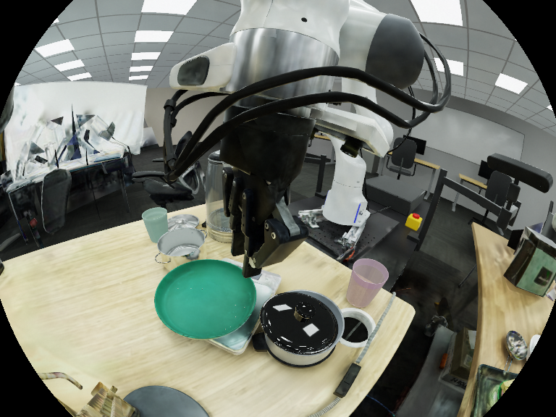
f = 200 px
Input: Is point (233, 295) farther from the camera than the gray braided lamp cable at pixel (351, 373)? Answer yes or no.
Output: Yes
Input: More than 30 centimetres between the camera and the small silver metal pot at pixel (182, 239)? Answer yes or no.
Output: Yes
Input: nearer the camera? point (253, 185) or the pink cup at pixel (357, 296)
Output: Looking at point (253, 185) and the pink cup at pixel (357, 296), what sits nearer the lens is point (253, 185).
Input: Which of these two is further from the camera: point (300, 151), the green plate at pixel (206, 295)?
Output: In this photo, of point (300, 151) and the green plate at pixel (206, 295), the more distant one is the green plate at pixel (206, 295).
